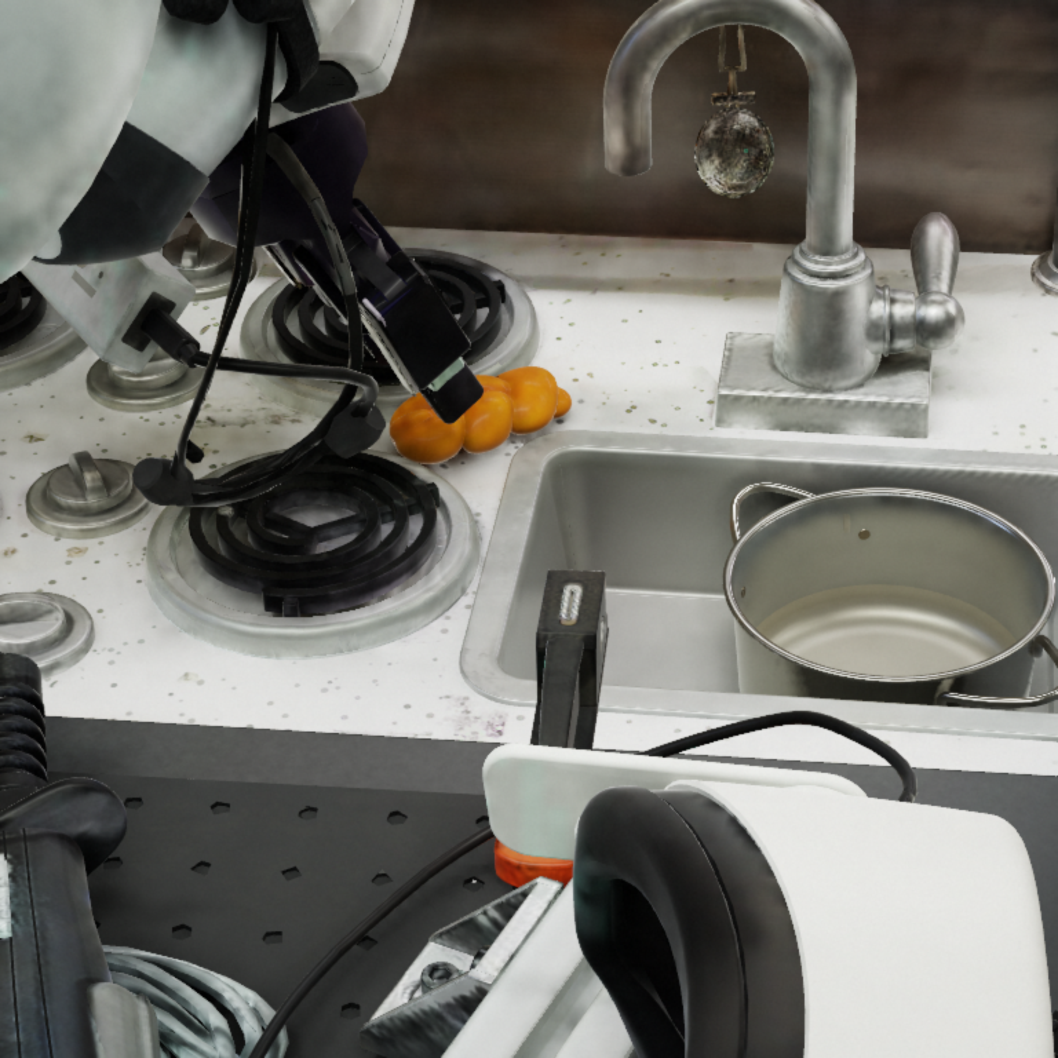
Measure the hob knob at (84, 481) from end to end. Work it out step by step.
Physical span ~ 3.5 cm
Edge pixels: (46, 481), (130, 481)
Span in the image = 130 - 46 = 84 px
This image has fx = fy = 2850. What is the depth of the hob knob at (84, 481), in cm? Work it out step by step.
Depth = focal length * physical span / span in the image = 2850 * 3.5 / 84 = 118.8 cm
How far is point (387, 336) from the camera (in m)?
1.08
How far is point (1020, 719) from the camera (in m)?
1.05
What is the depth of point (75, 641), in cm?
110.7
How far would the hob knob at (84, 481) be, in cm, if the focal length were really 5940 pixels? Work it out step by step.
Depth = focal length * physical span / span in the image = 5940 * 3.5 / 84 = 247.5 cm
